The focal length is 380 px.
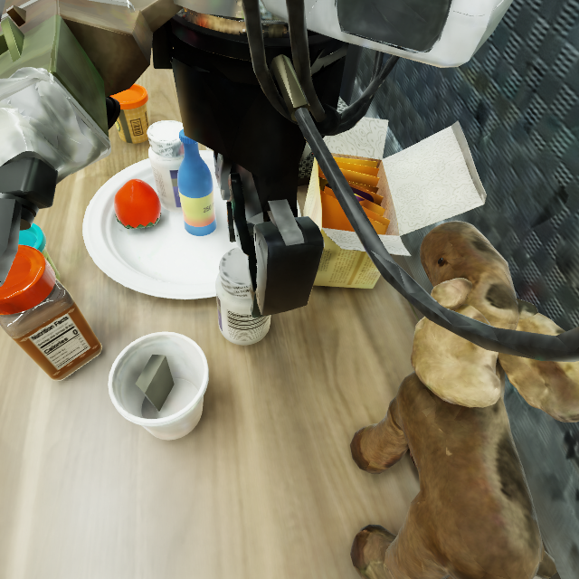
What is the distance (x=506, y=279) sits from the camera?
0.191 m

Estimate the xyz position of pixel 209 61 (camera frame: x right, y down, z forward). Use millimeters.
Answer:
(-29, -83, 138)

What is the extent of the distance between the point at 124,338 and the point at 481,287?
0.910ft

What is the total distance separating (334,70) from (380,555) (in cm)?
25.9

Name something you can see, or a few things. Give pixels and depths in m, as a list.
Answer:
- red lidded spice jar (56, 328): 0.259 m
- blue bottle (200, 195): 0.358 m

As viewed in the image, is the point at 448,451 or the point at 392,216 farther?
the point at 392,216

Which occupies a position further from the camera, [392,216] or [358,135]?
[358,135]

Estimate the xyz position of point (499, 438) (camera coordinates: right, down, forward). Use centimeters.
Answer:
(10.3, 7.3, 18.6)

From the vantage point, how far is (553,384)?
170mm

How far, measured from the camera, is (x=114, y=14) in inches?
4.38

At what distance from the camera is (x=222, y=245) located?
0.396 m

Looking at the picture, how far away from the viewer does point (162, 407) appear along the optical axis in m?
0.286

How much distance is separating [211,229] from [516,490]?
13.03 inches

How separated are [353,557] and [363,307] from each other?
7.99 inches

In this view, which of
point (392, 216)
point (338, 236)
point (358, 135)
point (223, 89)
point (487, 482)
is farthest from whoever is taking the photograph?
point (358, 135)

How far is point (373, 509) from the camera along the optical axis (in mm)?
267

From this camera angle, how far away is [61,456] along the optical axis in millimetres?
267

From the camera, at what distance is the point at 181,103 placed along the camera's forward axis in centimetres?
16.4
